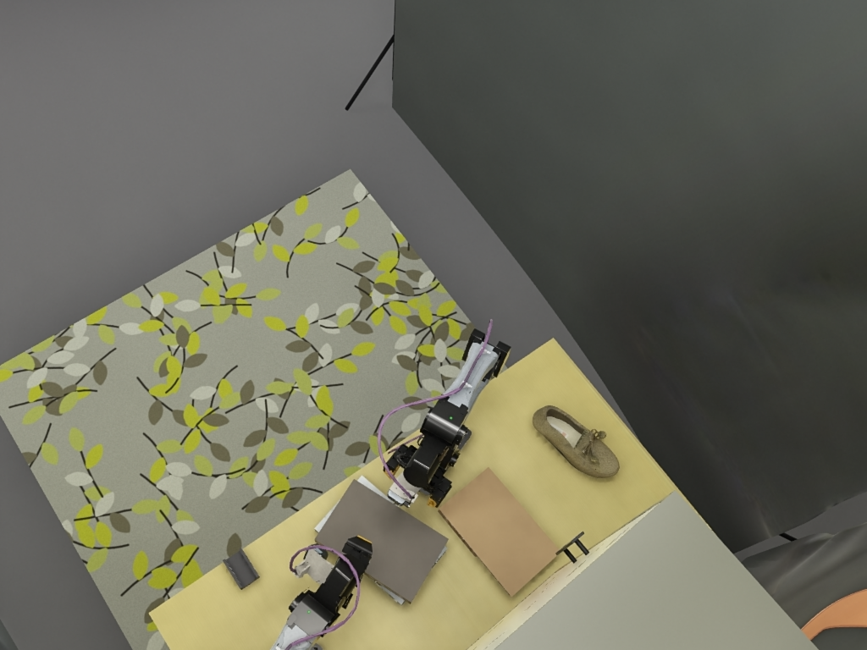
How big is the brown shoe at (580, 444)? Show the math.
Actual span: about 23.6 cm
Opposite edges: (532, 420), (618, 464)
Apparent span = sqrt((618 - 532)^2 + (464 - 420)^2) = 97 px
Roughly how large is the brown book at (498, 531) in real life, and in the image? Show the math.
Actual span: about 26.3 cm
Opposite edges: (462, 488), (535, 575)
Apparent span = sqrt((535 - 462)^2 + (575 - 488)^2) = 114 px
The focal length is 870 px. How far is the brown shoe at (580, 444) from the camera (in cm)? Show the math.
Distance from the camera = focal length * actual span / apparent span = 870 * 23.6 / 97 = 211.7 cm
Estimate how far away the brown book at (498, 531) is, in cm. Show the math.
Distance from the camera = focal length * actual span / apparent span = 870 * 26.3 / 114 = 200.7 cm
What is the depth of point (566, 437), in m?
2.177
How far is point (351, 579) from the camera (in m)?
1.684
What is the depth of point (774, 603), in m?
1.156
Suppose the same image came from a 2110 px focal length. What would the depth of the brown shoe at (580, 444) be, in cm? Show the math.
Distance from the camera = focal length * actual span / apparent span = 2110 * 23.6 / 97 = 513.4 cm
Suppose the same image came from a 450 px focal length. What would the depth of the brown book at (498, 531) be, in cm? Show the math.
Distance from the camera = focal length * actual span / apparent span = 450 * 26.3 / 114 = 103.8 cm
